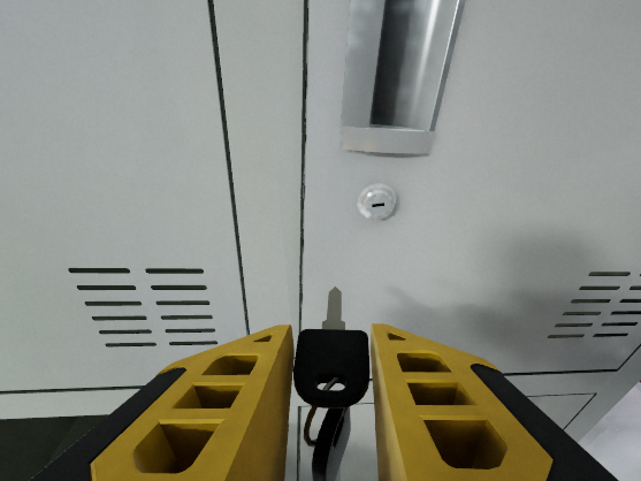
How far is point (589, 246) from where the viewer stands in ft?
0.508

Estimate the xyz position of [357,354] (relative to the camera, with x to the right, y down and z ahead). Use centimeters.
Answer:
(1.1, 3.4, 8.3)

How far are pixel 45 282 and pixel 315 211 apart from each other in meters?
0.145

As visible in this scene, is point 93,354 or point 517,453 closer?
point 517,453

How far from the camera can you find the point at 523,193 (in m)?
0.136

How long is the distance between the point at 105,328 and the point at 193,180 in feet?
0.370

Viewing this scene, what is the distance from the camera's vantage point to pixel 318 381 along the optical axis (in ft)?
0.258

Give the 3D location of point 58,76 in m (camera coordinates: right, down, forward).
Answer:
(-0.095, -0.060, 0.105)

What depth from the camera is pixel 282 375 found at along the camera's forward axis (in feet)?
0.255

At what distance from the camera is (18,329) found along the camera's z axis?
16.7 centimetres

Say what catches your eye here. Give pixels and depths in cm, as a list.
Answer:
- locker key [318, 350]: 8.6 cm

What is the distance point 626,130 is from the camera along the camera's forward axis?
0.122 meters

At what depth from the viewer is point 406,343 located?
74mm

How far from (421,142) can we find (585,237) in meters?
0.119

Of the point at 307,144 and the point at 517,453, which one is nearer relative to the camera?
the point at 517,453

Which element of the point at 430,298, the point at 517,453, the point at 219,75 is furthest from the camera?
the point at 430,298

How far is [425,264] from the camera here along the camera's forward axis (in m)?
0.155

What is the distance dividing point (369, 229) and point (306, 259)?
37 mm
